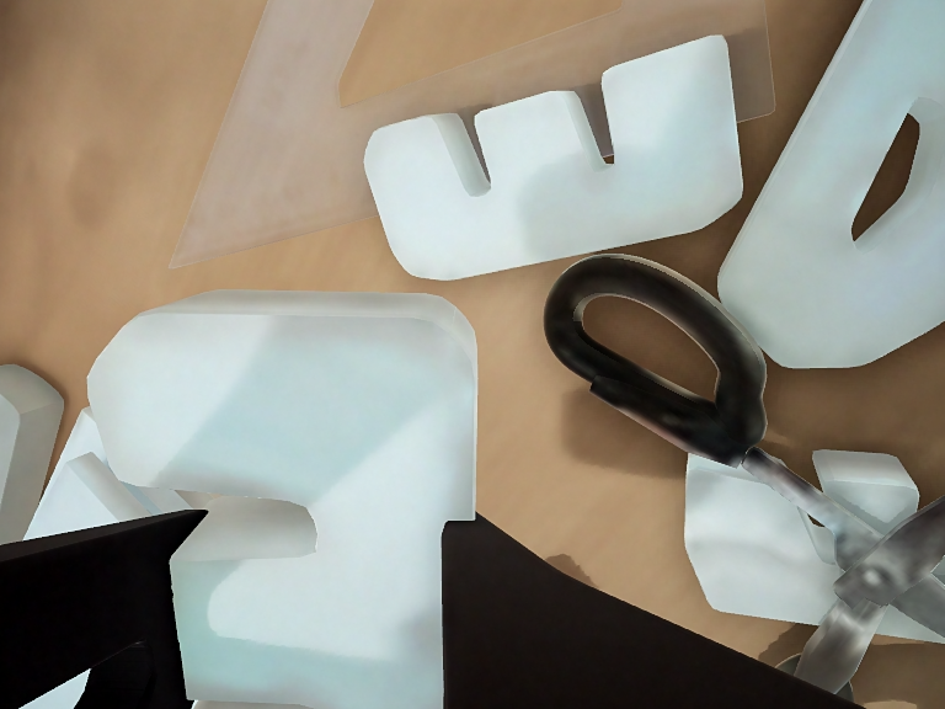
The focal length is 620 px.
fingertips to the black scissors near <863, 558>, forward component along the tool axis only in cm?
3.2 cm
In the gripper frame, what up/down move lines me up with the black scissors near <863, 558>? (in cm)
down by 2.0 cm
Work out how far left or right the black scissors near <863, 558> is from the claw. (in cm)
right by 8.3 cm
